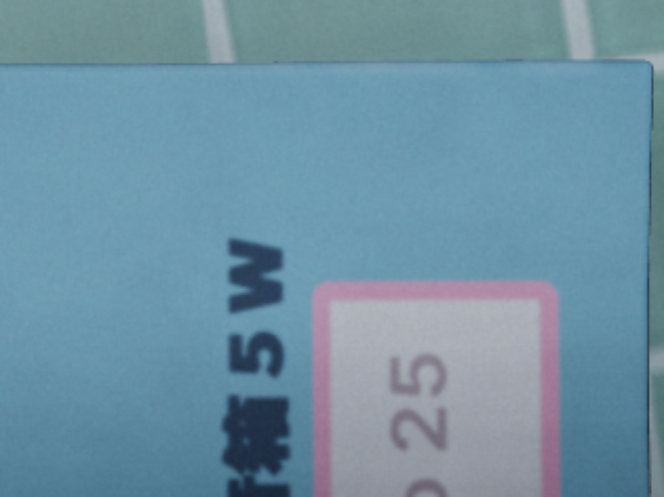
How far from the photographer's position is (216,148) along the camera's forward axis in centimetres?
15.8

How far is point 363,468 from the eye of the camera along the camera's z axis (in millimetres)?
159

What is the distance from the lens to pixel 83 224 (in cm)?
15.8

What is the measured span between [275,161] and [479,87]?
0.062 feet

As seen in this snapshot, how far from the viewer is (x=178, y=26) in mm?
244

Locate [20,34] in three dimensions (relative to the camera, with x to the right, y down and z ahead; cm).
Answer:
(-4.2, -2.9, 24.3)

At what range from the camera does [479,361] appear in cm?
15.9

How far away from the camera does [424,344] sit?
0.523 feet

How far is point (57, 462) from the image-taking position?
0.518ft

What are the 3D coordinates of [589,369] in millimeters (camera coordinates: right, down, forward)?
(22, 10, 160)

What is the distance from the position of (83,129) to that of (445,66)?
0.032 m

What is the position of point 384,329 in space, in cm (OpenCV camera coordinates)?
(0.5, 0.7, 15.9)

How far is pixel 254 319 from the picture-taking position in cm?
15.9

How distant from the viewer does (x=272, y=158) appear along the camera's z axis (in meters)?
0.159
